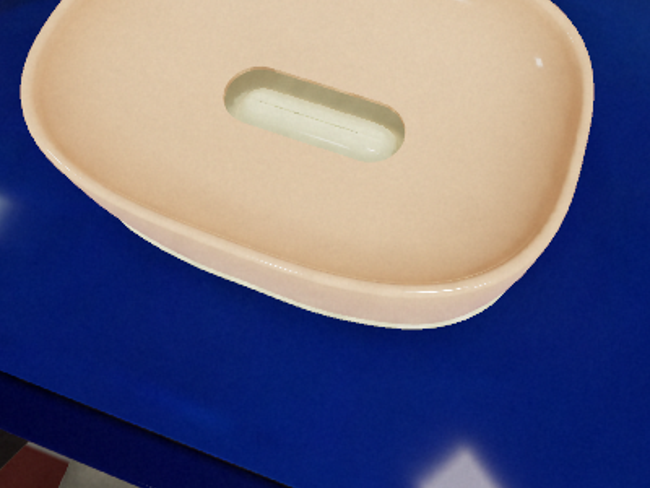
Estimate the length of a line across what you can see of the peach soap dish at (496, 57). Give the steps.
Actual span ≈ 13.1 cm
Opposite edges: (48, 17), (573, 192)
Span in pixels = √((573 - 48)² + (192 - 17)²) = 553 px
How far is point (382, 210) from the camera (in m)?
0.09
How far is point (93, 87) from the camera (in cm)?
9.8
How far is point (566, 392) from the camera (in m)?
0.10
